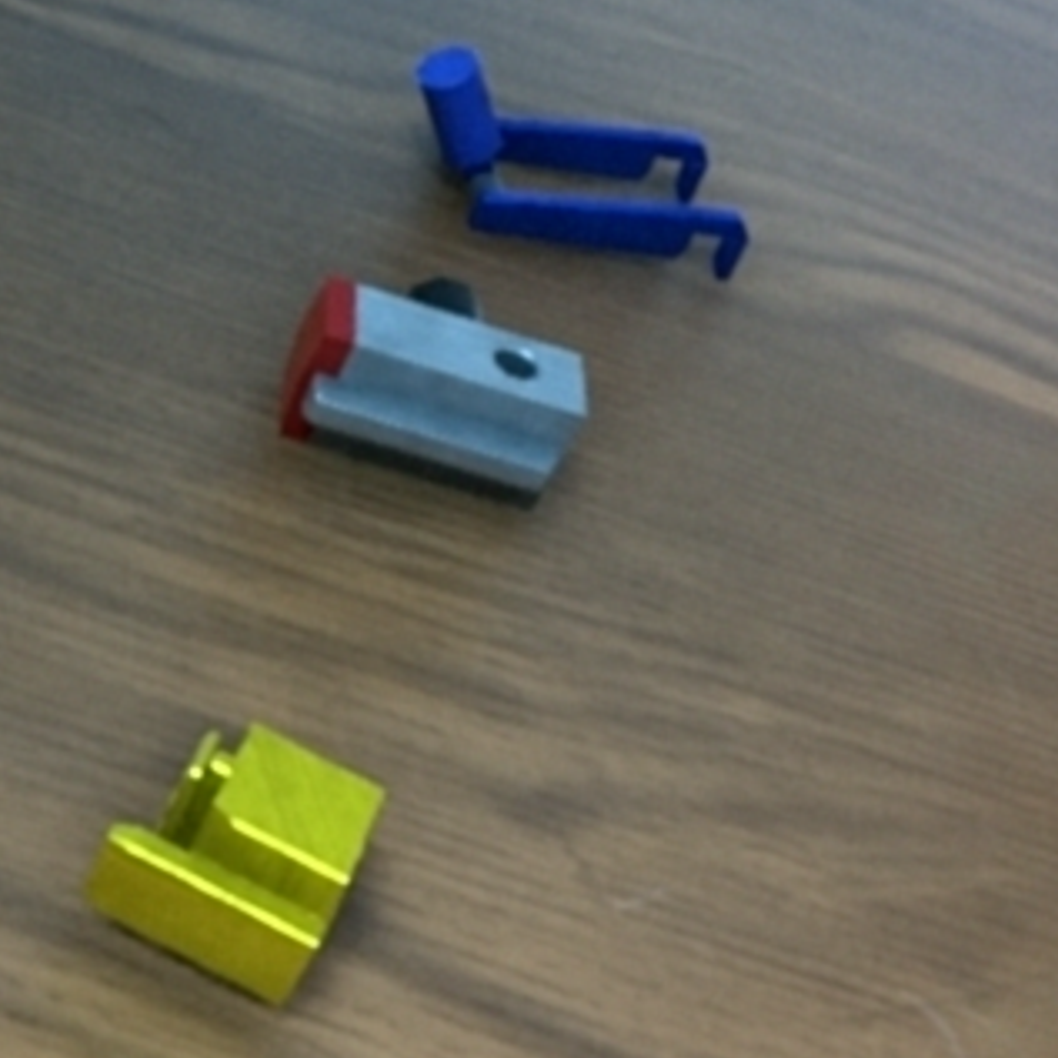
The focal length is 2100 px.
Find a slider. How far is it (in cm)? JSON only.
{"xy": [272, 852], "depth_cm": 26.9}
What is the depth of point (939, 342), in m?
0.480
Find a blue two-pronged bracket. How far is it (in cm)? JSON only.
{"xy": [625, 158], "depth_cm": 47.4}
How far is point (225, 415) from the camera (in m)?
0.371
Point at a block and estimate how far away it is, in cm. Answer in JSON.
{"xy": [448, 412], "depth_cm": 36.5}
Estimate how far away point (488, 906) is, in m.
0.306
